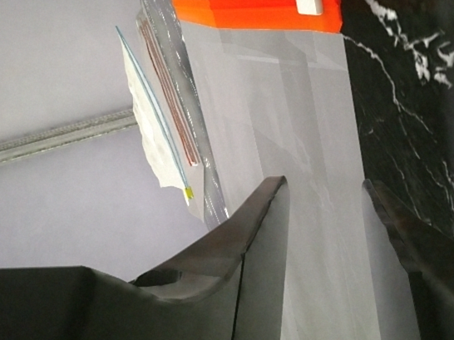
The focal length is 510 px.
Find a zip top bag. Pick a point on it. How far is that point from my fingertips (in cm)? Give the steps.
Where the fingertips would meet: at (323, 174), depth ≈ 14.5 cm
Zip top bag: at (155, 140), depth ≈ 72.5 cm
Forward = object depth - fingertip depth = 72.5 - 14.5 = 58.0 cm
Right of the fingertips ≈ -20.5 cm
Down from the fingertips ≈ 1.6 cm
Distance = sqrt(forward^2 + right^2 + down^2) = sqrt(58.0^2 + (-20.5)^2 + 1.6^2) = 61.5 cm
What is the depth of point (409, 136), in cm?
16.9
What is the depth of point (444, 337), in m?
0.070
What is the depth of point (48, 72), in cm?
85.4
